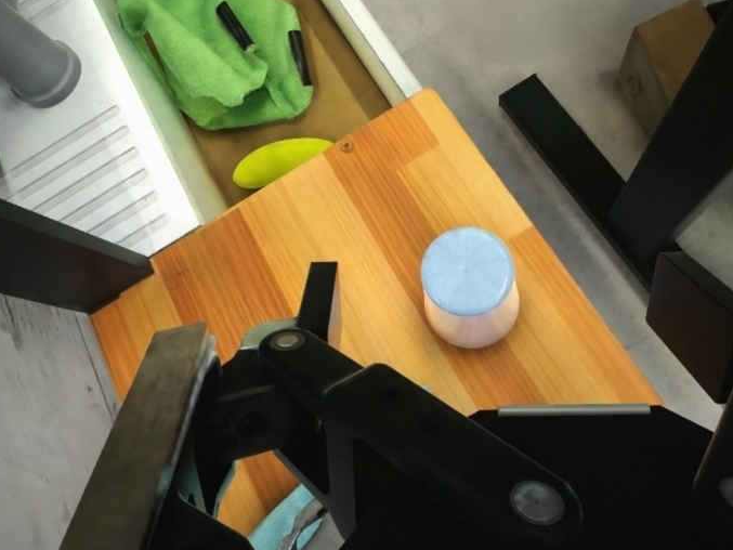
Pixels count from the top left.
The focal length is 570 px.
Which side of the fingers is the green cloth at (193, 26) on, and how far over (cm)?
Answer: 18.4cm to the left.
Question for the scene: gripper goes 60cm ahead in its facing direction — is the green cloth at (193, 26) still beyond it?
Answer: Nope.
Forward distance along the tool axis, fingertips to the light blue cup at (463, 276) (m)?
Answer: ~0.059m.
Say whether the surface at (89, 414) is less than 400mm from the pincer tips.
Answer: Yep.
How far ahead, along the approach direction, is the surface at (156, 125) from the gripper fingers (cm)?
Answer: ~23.0cm.
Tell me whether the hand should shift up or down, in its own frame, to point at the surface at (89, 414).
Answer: Down.
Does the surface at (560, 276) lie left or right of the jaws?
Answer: Right.
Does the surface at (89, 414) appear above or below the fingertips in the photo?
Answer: Below.
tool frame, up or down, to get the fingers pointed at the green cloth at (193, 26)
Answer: Up.
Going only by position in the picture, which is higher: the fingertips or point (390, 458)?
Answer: The fingertips.
